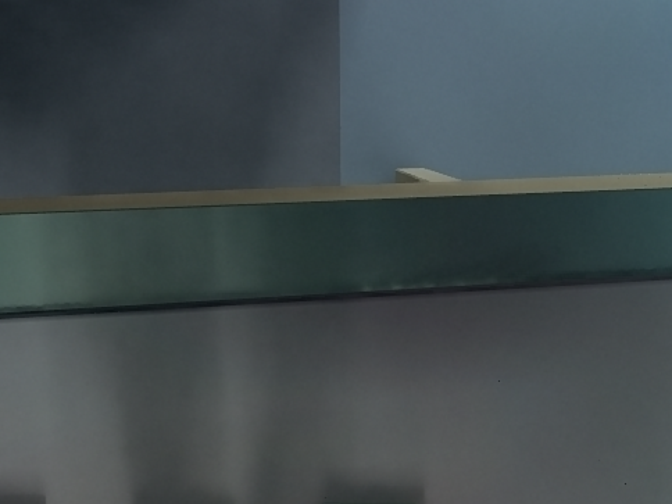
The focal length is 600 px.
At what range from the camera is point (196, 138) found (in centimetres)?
76.9

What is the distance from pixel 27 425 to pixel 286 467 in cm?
4.8

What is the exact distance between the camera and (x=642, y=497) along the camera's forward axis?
0.128m

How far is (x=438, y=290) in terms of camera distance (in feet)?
0.367

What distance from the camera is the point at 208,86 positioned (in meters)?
0.755

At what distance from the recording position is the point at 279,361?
110 mm

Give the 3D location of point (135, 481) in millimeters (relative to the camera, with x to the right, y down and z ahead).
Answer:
(-39, 42, 111)

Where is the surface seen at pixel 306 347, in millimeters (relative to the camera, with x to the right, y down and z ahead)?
(-7, 17, 110)

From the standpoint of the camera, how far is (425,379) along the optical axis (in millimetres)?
115

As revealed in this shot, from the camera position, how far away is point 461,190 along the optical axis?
0.126m

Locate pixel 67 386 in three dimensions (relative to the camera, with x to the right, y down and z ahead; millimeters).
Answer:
(-50, 24, 104)

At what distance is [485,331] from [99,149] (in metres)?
0.742

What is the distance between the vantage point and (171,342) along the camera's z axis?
106 millimetres

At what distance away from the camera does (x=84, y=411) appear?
106 mm

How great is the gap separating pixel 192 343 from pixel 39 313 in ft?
0.092
